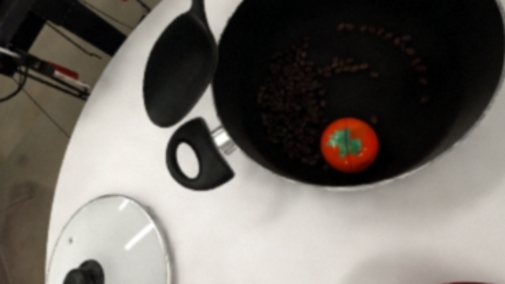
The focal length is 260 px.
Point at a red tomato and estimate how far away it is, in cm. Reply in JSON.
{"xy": [356, 137], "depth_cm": 26.3}
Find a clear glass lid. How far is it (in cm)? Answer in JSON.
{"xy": [95, 279], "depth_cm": 35.9}
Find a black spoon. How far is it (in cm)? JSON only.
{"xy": [168, 74], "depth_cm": 24.7}
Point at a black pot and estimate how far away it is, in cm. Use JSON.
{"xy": [288, 8], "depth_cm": 33.2}
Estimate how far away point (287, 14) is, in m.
0.339
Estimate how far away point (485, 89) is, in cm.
19.9
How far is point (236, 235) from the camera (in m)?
0.335
